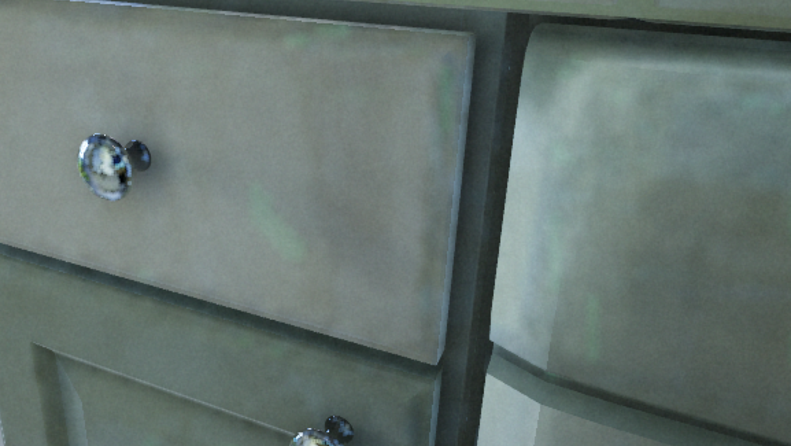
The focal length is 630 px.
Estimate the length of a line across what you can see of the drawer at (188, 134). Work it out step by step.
Actual size ≈ 14.3 cm
Edge pixels: (174, 292), (200, 9)
Size in pixels = √((200 − 174)² + (292 − 9)²) = 284 px
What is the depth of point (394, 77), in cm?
24.4
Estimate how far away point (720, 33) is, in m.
0.215
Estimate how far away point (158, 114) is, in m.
0.296
